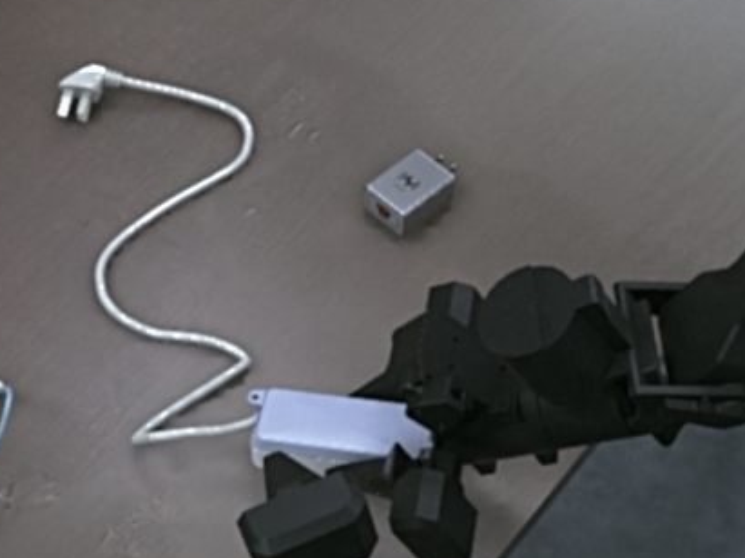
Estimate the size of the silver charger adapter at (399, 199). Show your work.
True size ~ 5.9 cm
Opposite edges: (376, 217), (441, 167)
Size in pixels = sqrt((441 - 376)**2 + (217 - 167)**2) = 82 px
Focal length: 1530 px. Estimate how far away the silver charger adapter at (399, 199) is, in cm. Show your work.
Depth = focal length * true size / size in pixels = 1530 * 5.9 / 82 = 110.1 cm
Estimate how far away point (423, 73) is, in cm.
120.7
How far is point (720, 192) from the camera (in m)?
1.119
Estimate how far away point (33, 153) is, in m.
1.201
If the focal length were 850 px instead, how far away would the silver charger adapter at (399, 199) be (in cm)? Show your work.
Depth = focal length * true size / size in pixels = 850 * 5.9 / 82 = 61.2 cm
